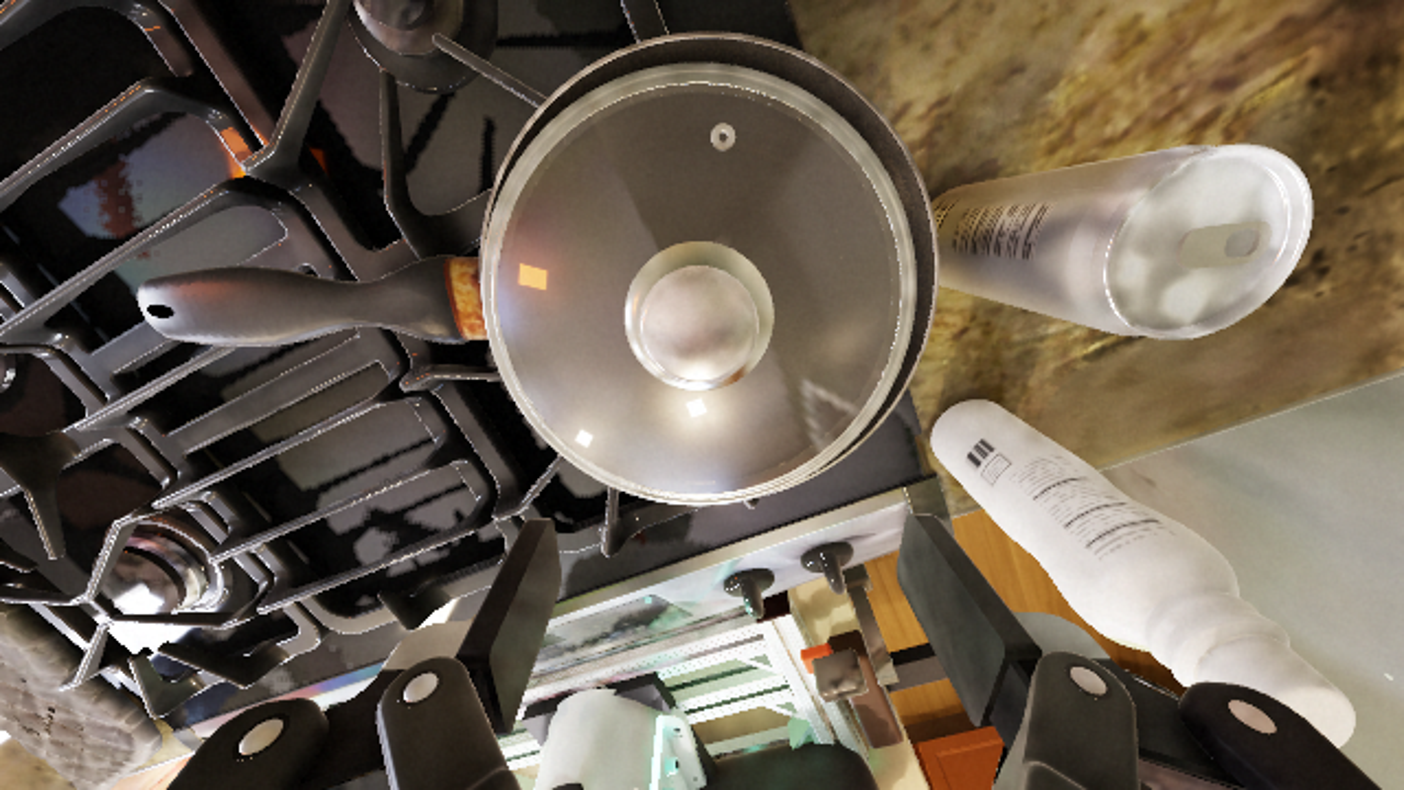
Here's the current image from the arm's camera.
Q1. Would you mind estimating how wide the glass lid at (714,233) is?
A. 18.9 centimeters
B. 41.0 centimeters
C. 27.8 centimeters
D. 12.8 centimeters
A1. A

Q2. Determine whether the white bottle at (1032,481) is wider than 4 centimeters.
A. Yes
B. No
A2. A

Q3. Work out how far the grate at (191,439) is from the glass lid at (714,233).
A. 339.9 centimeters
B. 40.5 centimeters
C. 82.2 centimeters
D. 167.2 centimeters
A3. B

